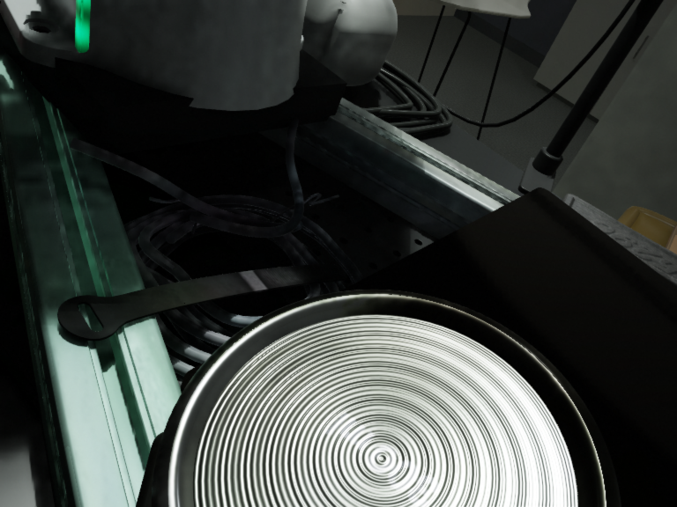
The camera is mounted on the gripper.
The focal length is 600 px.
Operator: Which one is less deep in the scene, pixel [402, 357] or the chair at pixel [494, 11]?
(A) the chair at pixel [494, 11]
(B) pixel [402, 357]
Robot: B
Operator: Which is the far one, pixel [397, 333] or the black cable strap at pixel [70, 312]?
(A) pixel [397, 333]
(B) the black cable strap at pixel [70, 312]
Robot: B
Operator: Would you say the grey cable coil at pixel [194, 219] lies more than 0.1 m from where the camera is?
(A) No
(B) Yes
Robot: B
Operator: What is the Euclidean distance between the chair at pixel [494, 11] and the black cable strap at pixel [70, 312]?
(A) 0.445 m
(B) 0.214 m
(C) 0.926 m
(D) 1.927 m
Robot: D
